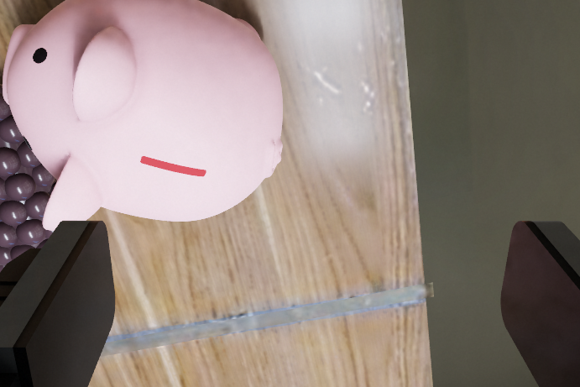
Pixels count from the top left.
* **L/R of the pink piggy bank at (86, 77) w.r.t. gripper:** left
* **gripper lateral delta to point (129, 160):** left by 0.074 m
* **gripper advance needed to reach the pink piggy bank at (86, 77):** 0.145 m
* **lateral gap from the fingertips to point (273, 164):** left by 0.007 m
